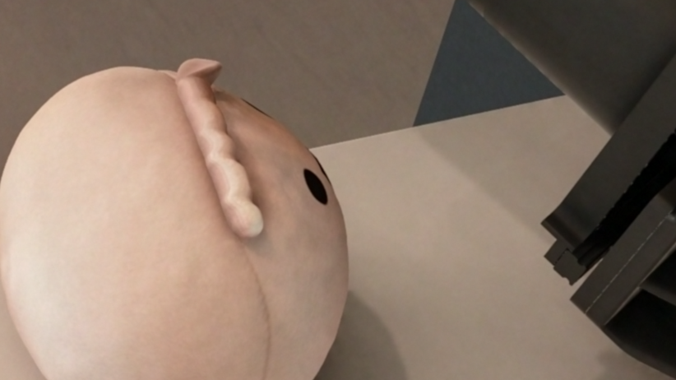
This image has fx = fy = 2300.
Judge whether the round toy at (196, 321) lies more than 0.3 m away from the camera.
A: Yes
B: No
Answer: A
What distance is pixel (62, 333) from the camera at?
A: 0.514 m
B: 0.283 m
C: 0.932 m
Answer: A
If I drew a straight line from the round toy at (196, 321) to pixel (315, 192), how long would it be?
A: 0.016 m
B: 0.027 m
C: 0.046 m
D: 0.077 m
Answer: C
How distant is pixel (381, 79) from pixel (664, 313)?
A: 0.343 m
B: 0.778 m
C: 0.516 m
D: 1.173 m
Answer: D
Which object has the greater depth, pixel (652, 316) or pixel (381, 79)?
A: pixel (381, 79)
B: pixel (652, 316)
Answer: A
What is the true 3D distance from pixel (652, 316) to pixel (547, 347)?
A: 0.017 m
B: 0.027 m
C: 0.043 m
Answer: C
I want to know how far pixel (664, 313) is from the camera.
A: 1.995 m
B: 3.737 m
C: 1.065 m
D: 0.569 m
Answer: D
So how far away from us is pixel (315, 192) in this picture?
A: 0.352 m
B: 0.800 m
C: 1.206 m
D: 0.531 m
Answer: D
